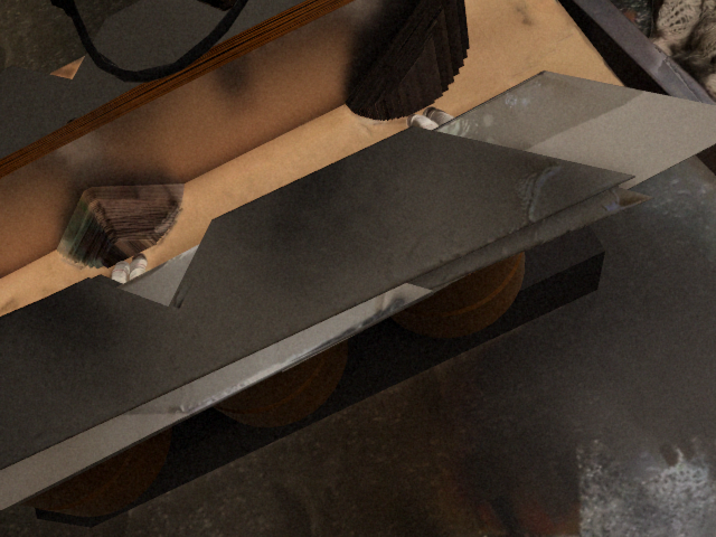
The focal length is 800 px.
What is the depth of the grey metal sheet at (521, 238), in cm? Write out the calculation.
Actual size ≈ 13.4 cm
Edge pixels: (411, 284), (635, 192)
Apparent size = √((635 − 411)² + (284 − 192)²) = 242 px
Depth = focal length × actual size ÷ apparent size = 800 × 13.4 ÷ 242 = 44.3 cm
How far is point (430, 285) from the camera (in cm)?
44.5
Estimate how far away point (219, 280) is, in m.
0.472
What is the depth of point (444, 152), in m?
0.474
